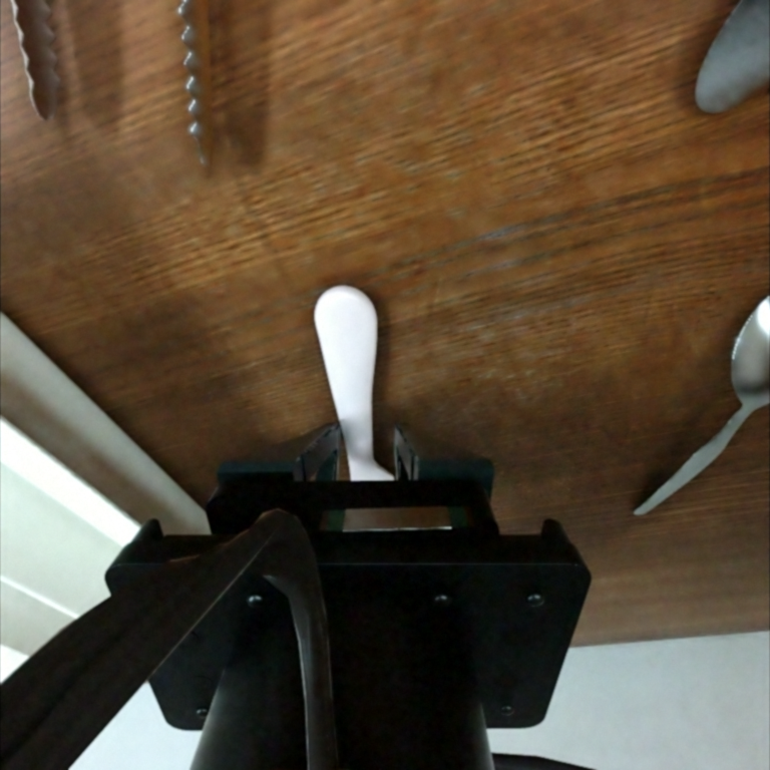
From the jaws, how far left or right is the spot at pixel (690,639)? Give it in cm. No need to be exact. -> right by 28
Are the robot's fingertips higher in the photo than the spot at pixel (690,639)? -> yes
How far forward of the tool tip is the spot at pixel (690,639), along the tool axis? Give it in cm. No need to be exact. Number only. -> 6
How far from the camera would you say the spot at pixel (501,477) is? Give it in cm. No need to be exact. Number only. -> 21
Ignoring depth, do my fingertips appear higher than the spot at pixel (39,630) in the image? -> yes
